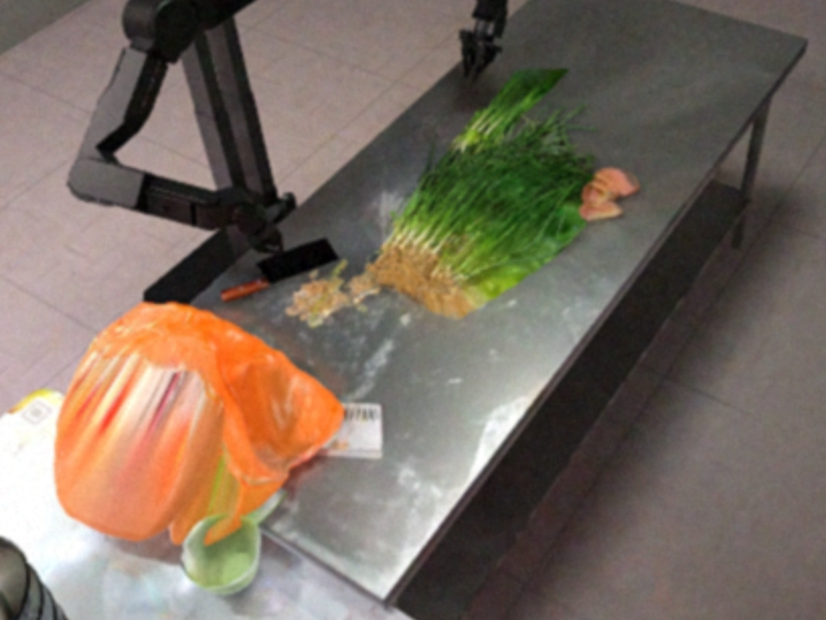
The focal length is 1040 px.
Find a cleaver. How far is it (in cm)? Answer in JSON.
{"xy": [304, 254], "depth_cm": 241.7}
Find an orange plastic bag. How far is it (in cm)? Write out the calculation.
Position in the image: (124, 426)
Edges: (127, 538), (245, 332)
Apparent size = sqrt((245 - 127)**2 + (538 - 332)**2) = 237 px
True size ~ 46.4 cm
Depth = focal length * true size / apparent size = 1040 * 46.4 / 237 = 203.6 cm
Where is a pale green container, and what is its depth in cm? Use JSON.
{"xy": [231, 576], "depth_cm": 190.4}
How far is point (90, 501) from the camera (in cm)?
192.6
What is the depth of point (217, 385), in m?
1.951
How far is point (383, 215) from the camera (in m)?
2.503
